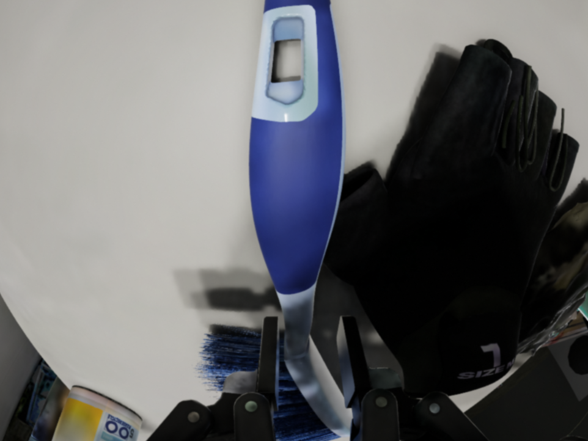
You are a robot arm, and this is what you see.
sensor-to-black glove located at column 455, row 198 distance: 83 millimetres
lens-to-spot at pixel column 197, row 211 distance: 108 millimetres
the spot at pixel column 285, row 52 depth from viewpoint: 79 millimetres
